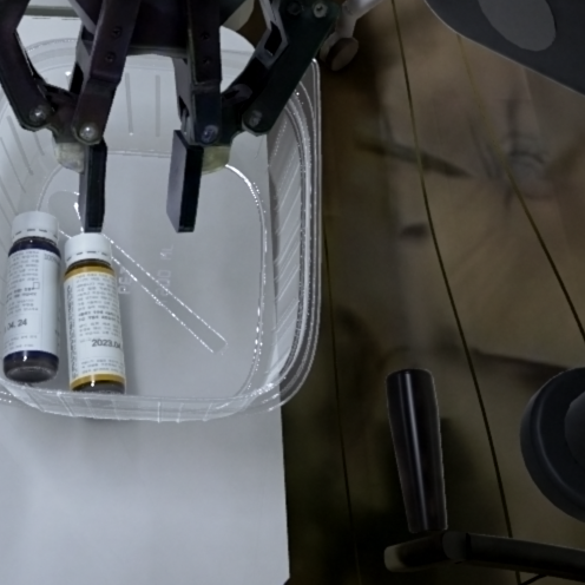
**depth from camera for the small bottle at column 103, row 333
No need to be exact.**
40 centimeters

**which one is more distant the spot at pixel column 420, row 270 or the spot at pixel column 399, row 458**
the spot at pixel column 420, row 270

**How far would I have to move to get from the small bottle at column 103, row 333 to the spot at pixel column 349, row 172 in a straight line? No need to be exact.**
100 centimeters

